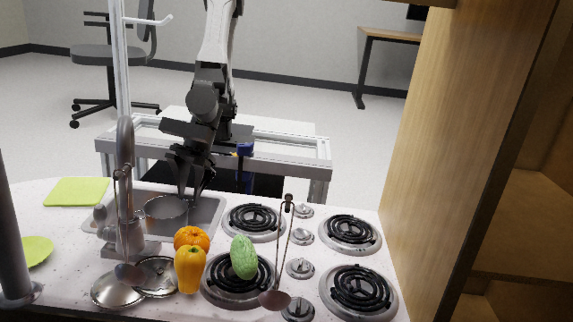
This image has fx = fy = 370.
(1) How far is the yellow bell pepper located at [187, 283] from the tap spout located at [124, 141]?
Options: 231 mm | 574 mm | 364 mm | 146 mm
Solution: 231 mm
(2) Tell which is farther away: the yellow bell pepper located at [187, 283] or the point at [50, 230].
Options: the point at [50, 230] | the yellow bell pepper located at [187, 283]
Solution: the point at [50, 230]
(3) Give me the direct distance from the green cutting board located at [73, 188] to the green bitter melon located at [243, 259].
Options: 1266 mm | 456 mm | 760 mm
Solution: 456 mm
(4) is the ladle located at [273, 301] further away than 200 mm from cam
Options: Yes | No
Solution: Yes
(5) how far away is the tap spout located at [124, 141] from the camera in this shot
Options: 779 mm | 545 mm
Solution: 545 mm
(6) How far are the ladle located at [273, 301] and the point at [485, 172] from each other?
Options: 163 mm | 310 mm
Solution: 310 mm
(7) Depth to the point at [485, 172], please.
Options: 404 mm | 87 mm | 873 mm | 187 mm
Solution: 404 mm
